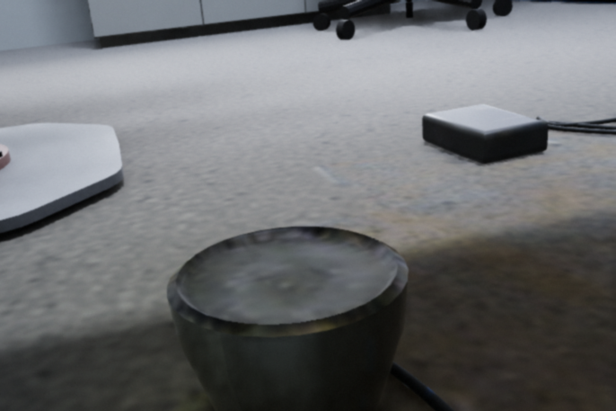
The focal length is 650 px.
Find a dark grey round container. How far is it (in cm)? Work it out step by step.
Position in the image: (268, 306)
Opposite edges: (175, 329), (403, 329)
Apparent span = 403 - 175 = 228 px
True span ≈ 10.6 cm
Distance from the camera = focal length · true span / apparent span = 650 · 10.6 / 228 = 30.2 cm
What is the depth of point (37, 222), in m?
0.649
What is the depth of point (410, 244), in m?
0.515
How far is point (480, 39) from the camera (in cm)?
163.8
